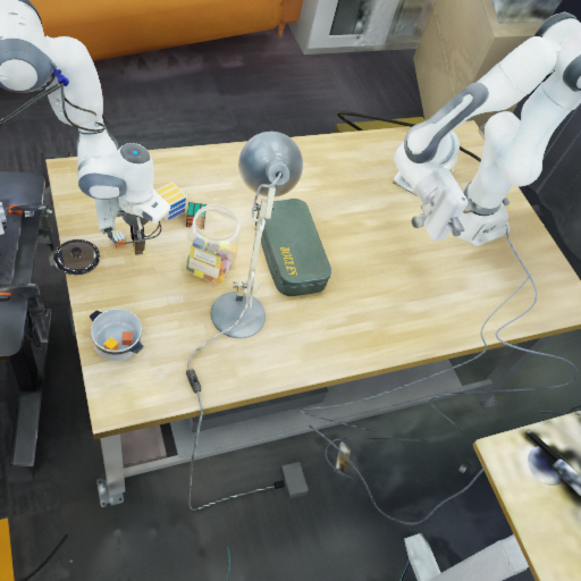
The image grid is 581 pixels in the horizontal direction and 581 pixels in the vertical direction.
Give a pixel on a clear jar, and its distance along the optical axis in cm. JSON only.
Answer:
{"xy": [218, 242], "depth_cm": 168.0}

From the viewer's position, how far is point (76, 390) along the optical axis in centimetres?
234.3

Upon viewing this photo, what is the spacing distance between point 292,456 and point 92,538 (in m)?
0.726

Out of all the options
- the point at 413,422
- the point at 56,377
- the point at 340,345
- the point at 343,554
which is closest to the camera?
the point at 340,345

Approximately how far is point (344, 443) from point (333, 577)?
0.474 meters

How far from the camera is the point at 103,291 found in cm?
174.1

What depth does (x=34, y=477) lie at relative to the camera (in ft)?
7.044

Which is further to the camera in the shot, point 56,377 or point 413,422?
point 413,422

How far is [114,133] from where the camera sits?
3113 millimetres

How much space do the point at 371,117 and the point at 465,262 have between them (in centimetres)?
64.2

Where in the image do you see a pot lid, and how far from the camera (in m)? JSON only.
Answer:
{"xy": [70, 252], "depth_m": 1.757}

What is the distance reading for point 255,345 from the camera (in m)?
1.730

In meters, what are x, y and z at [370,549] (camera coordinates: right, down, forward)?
(0.274, 0.889, 2.212)

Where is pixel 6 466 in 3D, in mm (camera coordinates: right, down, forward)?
(-947, 588, 2149)

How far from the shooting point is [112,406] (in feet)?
5.122

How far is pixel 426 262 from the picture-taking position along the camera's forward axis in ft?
6.594

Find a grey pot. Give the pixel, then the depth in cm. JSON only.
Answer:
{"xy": [102, 328], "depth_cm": 167.2}

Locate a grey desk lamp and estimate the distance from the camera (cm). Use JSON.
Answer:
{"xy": [278, 162], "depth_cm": 141.4}

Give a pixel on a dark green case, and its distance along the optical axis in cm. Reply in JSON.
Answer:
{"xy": [294, 226], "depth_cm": 189.8}

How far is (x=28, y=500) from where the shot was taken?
6.896 ft

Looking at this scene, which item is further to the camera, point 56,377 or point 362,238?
point 56,377

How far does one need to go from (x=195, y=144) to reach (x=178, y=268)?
1501 mm
